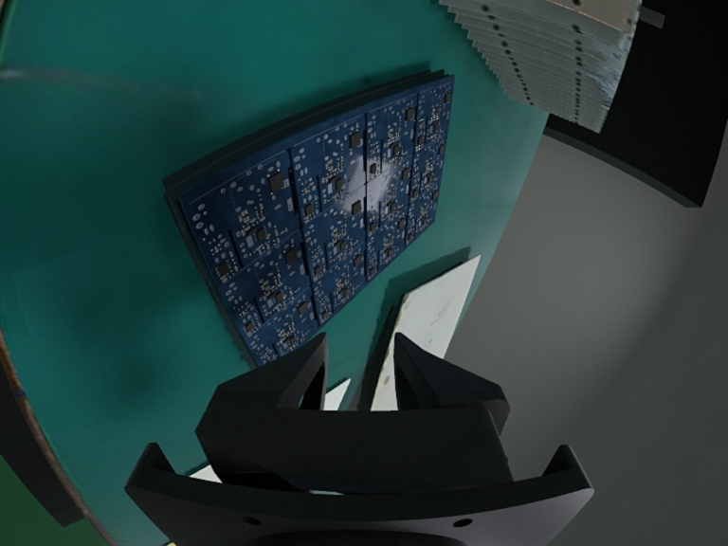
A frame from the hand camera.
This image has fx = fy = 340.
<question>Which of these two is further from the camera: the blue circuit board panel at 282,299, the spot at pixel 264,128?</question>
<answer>blue circuit board panel at 282,299</answer>
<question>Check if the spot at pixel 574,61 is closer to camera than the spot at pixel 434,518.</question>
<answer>No.</answer>
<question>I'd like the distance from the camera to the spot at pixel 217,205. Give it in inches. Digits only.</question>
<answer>4.5</answer>
